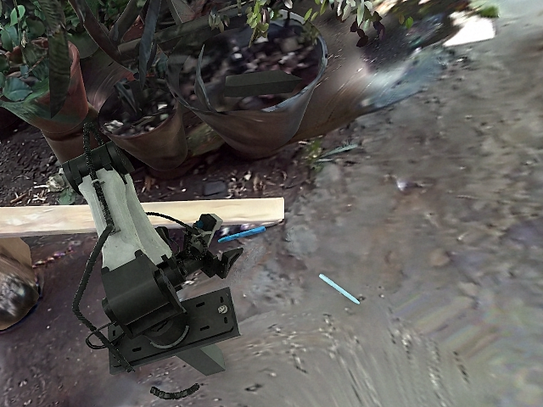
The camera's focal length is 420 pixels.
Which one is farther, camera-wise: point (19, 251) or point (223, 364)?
Point (19, 251).
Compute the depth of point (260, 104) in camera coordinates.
99.1 cm.
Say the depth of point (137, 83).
109.3 cm.
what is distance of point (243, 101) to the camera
100.6 cm.
